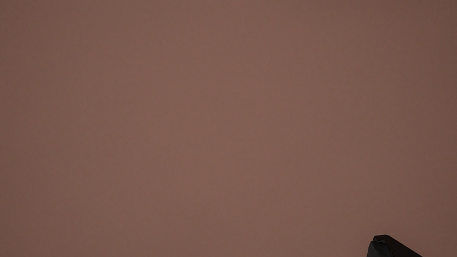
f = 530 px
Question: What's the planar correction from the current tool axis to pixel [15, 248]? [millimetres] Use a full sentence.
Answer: The alignment correction needed for pixel [15, 248] in the gripper frame is 58 mm to the left and 36 mm down.

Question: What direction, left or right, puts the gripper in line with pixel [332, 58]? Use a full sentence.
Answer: To line up with pixel [332, 58], the gripper must shift right.

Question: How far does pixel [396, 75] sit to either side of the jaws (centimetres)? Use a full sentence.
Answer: To be in line with pixel [396, 75], the fingertips should slide 5.3 cm to the right.

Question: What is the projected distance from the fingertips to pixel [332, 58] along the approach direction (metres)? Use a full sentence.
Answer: The forward distance from the fingertips along the tool axis to pixel [332, 58] is 0.069 m.

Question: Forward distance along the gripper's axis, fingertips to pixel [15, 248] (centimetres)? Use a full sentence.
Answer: In the pointing direction, the distance still to close between the jaws and pixel [15, 248] is 4.9 cm.

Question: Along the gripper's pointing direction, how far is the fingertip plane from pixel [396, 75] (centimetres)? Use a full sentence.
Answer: In the pointing direction, the distance still to close between the jaws and pixel [396, 75] is 6.3 cm.

